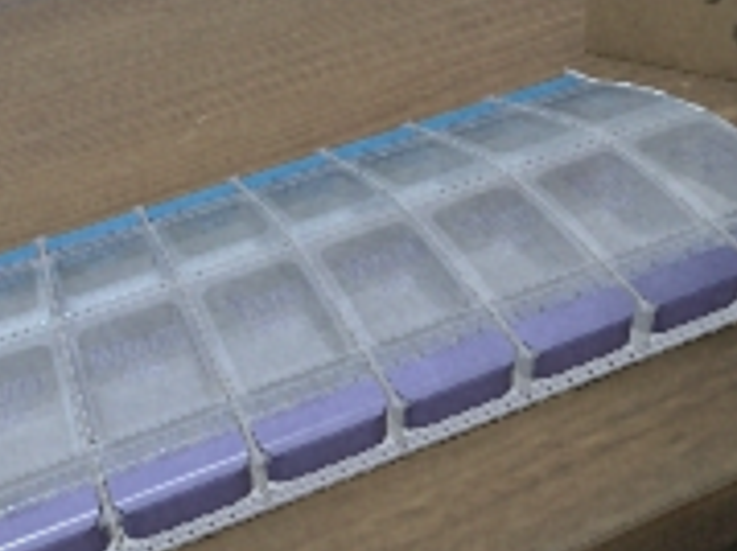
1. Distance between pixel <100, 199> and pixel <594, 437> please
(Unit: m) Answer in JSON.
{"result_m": 0.183}
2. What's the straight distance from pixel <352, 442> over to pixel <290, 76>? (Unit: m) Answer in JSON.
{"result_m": 0.219}
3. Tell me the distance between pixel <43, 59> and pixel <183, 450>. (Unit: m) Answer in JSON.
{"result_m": 0.305}
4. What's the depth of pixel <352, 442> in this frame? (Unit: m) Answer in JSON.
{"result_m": 0.183}
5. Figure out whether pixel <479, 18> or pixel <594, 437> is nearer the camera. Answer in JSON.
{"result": "pixel <594, 437>"}
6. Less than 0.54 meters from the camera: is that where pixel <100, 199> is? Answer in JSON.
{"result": true}
